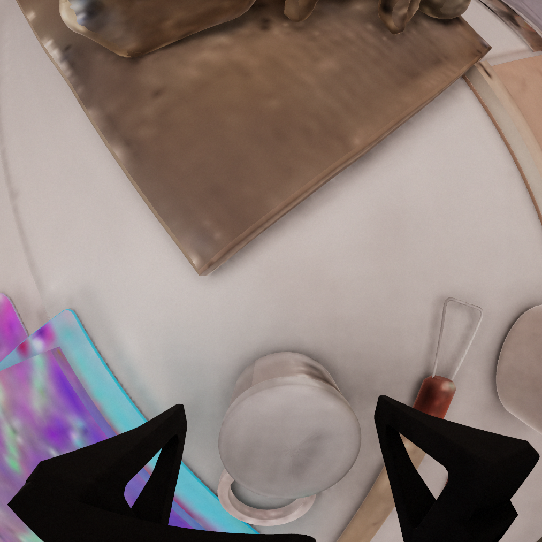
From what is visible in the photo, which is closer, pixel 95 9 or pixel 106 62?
pixel 95 9

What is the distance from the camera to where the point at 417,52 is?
0.439 feet

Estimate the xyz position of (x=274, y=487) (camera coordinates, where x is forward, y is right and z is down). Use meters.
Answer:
(0.104, 0.002, 0.094)

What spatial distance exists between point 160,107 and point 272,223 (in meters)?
0.088

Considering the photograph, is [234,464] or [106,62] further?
[106,62]

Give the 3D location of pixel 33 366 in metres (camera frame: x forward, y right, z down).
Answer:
(0.143, -0.157, 0.063)

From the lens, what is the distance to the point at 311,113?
133 mm

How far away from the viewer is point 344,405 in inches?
4.14

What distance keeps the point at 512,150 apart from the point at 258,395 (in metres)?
0.240

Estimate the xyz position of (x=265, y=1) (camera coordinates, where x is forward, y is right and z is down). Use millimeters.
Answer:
(134, -3, -174)

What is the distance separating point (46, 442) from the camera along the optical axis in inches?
5.53

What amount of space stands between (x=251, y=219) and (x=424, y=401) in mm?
142

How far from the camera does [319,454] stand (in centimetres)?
10.5

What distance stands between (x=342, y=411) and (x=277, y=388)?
0.028 meters

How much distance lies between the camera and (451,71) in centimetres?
13.4

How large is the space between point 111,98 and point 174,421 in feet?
0.565

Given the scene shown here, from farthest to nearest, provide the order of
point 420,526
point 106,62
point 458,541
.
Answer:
1. point 106,62
2. point 420,526
3. point 458,541

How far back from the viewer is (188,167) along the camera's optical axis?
0.435 feet

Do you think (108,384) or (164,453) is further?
(108,384)

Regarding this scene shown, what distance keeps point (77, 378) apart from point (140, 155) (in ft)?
0.472

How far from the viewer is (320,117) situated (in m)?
0.133

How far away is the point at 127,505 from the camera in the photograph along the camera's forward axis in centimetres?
5.9

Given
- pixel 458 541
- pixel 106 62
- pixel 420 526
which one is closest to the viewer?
pixel 458 541
